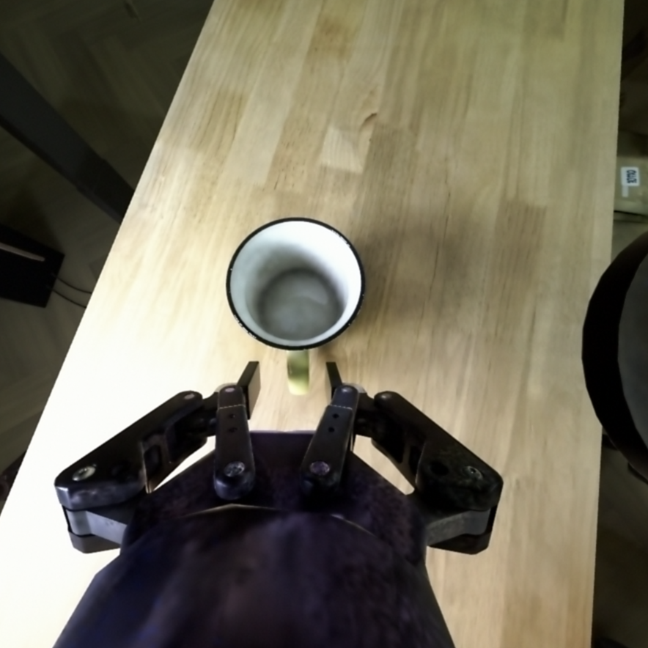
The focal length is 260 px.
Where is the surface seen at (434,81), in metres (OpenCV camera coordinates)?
(0.128, -0.291, 0.326)

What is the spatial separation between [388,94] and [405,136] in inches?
2.41

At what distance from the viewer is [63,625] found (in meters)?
0.198

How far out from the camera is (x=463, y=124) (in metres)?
0.317

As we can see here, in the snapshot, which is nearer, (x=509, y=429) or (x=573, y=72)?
(x=509, y=429)

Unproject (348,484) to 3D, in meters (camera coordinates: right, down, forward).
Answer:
(0.006, 0.049, 0.080)

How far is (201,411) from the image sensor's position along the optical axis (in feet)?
0.388

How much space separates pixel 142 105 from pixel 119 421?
1486 millimetres

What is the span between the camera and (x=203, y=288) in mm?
258

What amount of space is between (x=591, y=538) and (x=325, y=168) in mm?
432

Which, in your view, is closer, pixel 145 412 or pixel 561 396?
pixel 145 412

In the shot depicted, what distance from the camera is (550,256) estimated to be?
294mm

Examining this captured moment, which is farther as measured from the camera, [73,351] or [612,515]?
[612,515]

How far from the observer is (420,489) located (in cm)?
8.6

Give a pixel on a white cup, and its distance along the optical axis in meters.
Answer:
[293,268], 0.255 meters

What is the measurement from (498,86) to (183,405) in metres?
0.472

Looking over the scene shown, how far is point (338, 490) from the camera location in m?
0.078

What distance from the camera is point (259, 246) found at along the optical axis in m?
0.190
